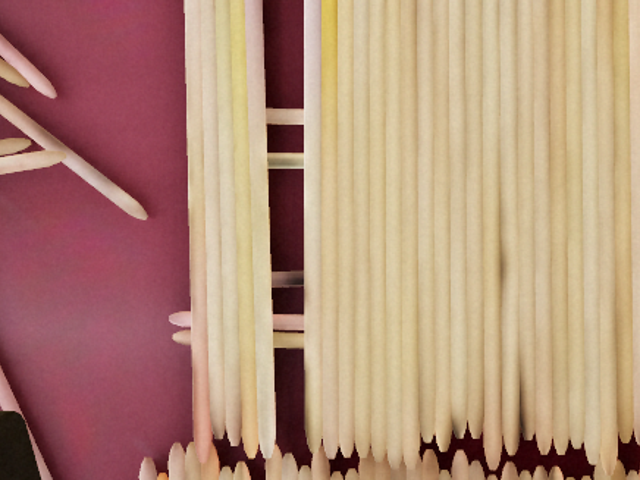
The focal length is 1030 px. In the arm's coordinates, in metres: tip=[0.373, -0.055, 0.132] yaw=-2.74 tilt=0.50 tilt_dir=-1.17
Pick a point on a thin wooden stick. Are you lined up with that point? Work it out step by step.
Thin wooden stick: at (128, 204)
Where the gripper would land: (433, 416)
Error right in the image ≈ -0.035 m
Error up in the image ≈ 0.025 m
Image right, in the arm's axes = (cos(yaw), sin(yaw)) = (cos(-2.74), sin(-2.74)) = (-0.920, -0.391)
Image up, in the arm's axes = (-sin(yaw), cos(yaw)) = (0.391, -0.920)
Move = error right · image right + error up · image up = -0.035 · (-0.920, -0.391) + 0.025 · (0.391, -0.920) = (0.042, -0.009) m
New position = tip + move = (0.373, -0.055) + (0.042, -0.009) = (0.415, -0.064) m
Distance to move = √(0.042² + (-0.009)²) = 0.043 m
Lined up (within 0.02 m)? 0.043 ≥ 0.02, so no
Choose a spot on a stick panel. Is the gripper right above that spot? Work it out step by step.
Stick panel: at (451, 203)
Where the gripper would land: (433, 416)
Error right in the image ≈ 0.002 m
Error up in the image ≈ 0.025 m
Image right, in the arm's axes = (cos(yaw), sin(yaw)) = (cos(-2.74), sin(-2.74)) = (-0.920, -0.391)
Image up, in the arm's axes = (-sin(yaw), cos(yaw)) = (0.391, -0.920)
Move = error right · image right + error up · image up = 0.002 · (-0.920, -0.391) + 0.025 · (0.391, -0.920) = (0.008, -0.024) m
New position = tip + move = (0.373, -0.055) + (0.008, -0.024) = (0.381, -0.079) m
Distance to move = √(0.008² + (-0.024)²) = 0.025 m
Lined up (within 0.02 m)? 0.025 ≥ 0.02, so no
